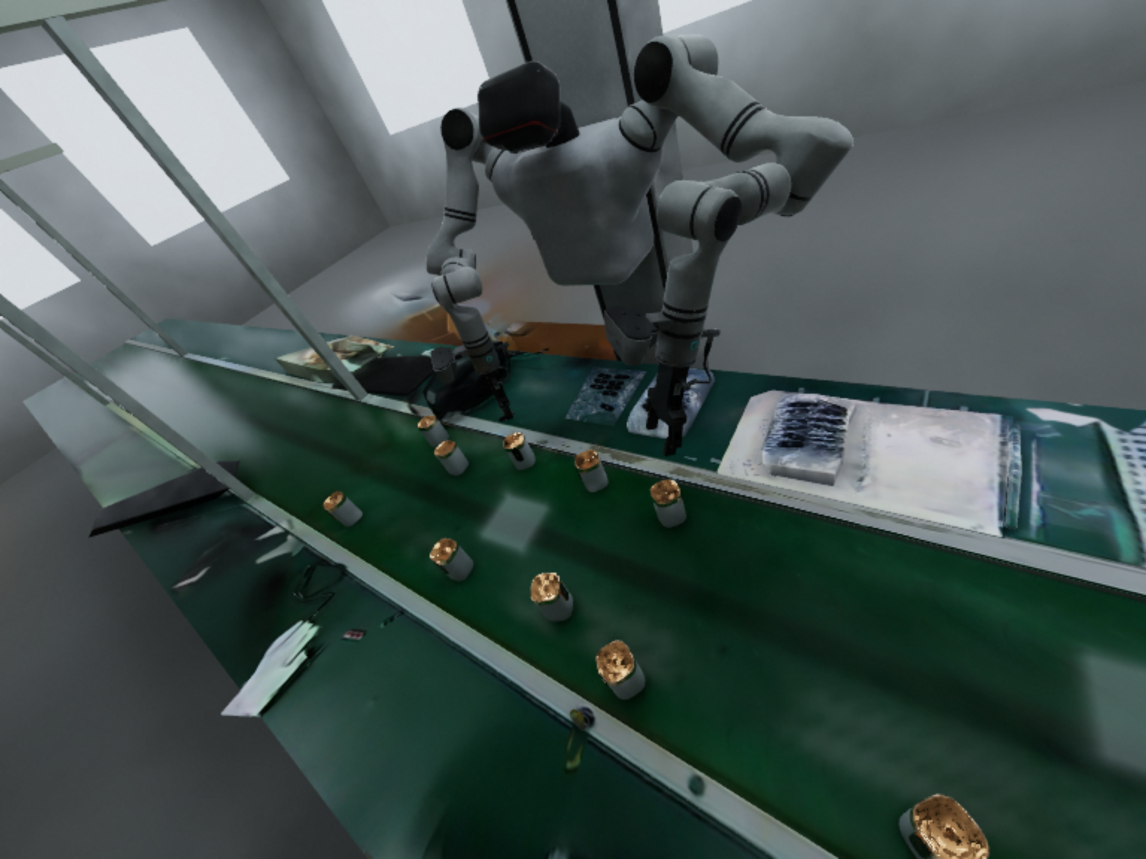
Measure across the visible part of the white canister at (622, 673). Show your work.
Actual size ~ 8.4 cm
Opposite edges: (604, 646), (636, 694)
Size in the image = sqrt((636 - 604)**2 + (694 - 646)**2) = 58 px
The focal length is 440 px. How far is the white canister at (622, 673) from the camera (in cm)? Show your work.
Distance from the camera = focal length * actual size / size in the image = 440 * 8.4 / 58 = 63.7 cm
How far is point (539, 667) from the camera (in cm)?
69.4
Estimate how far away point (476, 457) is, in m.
1.115
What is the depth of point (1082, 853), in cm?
41.5
